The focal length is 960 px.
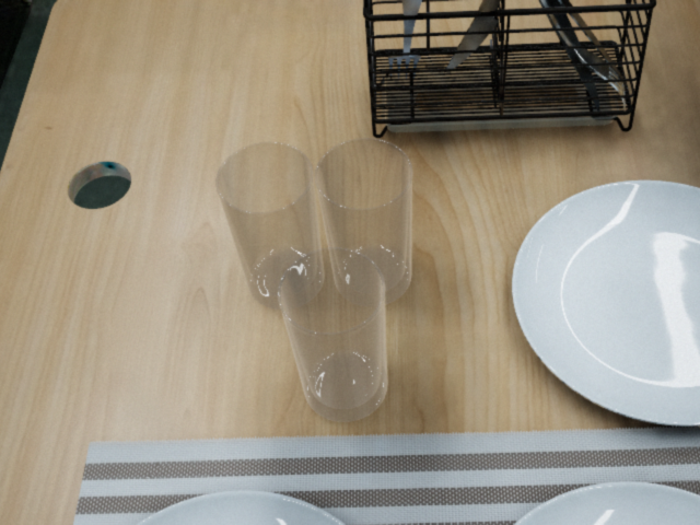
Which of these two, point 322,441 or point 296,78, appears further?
point 296,78

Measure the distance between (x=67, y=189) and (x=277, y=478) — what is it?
1.016ft

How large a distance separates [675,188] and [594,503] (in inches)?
10.13

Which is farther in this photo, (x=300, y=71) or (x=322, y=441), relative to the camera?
(x=300, y=71)

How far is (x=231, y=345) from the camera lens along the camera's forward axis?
0.66 m

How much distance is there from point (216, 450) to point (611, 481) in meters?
0.25

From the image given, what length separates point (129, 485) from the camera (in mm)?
602

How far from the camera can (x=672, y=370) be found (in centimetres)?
61.7

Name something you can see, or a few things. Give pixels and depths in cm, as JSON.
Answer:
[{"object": "clear glass", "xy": [277, 193], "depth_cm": 65.8}, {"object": "black wire cutlery basket", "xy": [469, 78], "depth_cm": 79.2}]

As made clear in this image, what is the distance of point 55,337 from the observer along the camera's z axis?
677mm

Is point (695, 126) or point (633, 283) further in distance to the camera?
point (695, 126)

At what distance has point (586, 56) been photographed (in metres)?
0.71

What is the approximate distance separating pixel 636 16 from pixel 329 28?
0.890ft

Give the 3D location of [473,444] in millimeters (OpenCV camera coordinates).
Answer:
(77, 114, 600)

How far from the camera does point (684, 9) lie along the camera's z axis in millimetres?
842

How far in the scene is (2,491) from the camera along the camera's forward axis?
0.61 metres

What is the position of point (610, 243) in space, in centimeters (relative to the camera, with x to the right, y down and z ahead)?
(18.7, -1.4, 68.3)

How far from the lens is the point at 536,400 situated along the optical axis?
61.8 centimetres
